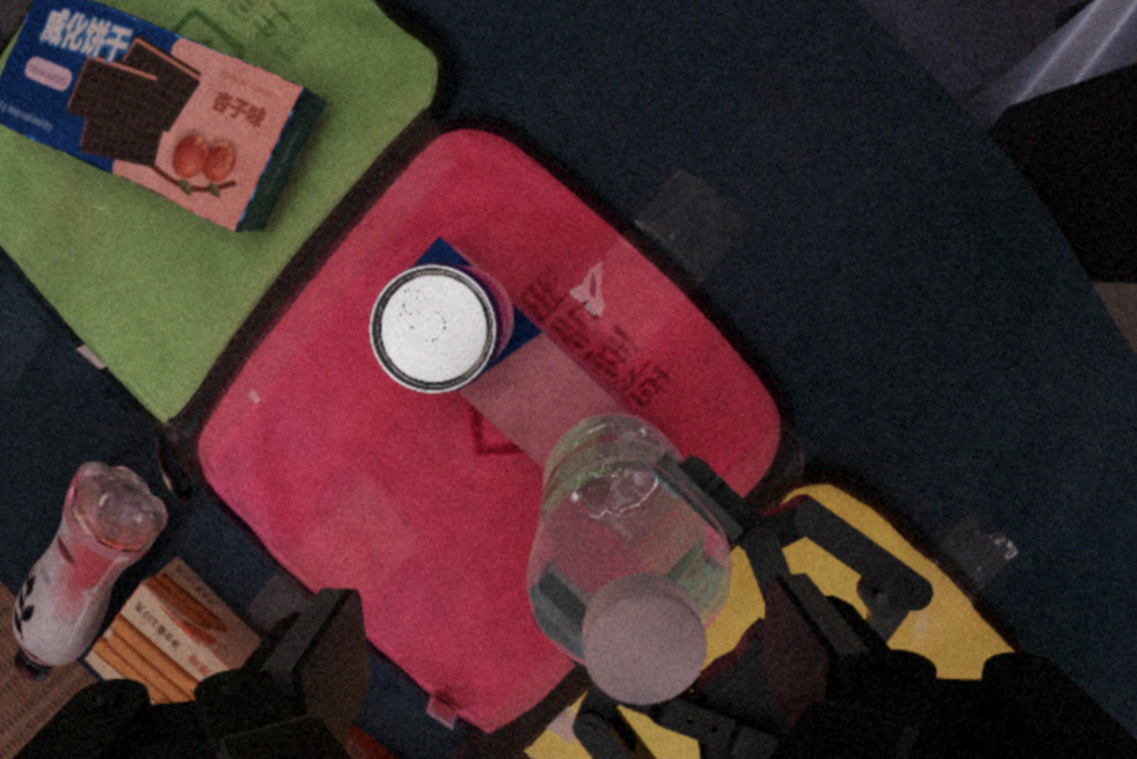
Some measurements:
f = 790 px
Does a 1 inch opening suffice to grasp the drink can near (437,307) across its width? True or false?
false

Depth estimate for the bottle near (49,601), please.
17.0 inches

depth check: the water bottle near (576,542) vs the drink can near (437,307), which is farther
the drink can

